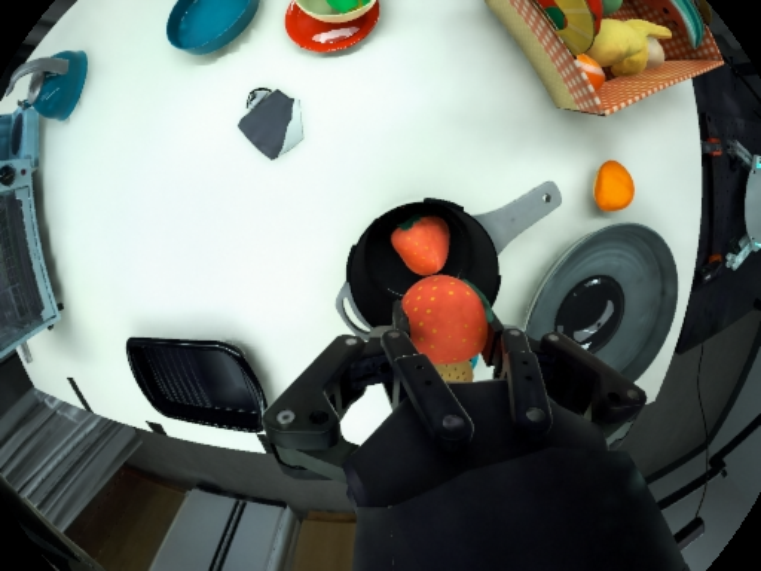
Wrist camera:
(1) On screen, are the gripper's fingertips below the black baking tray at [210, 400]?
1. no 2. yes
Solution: 1. no
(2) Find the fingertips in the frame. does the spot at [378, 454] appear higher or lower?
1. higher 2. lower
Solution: 2. lower
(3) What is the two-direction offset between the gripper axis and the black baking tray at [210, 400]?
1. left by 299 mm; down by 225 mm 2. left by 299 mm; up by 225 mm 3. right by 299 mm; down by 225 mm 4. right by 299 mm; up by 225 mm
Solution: 1. left by 299 mm; down by 225 mm
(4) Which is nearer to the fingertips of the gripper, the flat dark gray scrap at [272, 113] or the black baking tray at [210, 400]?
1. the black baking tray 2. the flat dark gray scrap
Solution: 2. the flat dark gray scrap
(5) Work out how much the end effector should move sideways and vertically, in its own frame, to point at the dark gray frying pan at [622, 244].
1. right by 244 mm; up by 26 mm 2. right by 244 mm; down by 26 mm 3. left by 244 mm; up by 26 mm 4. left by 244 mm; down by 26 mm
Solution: 1. right by 244 mm; up by 26 mm
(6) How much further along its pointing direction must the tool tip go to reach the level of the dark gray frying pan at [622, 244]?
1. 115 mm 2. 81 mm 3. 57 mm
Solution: 1. 115 mm
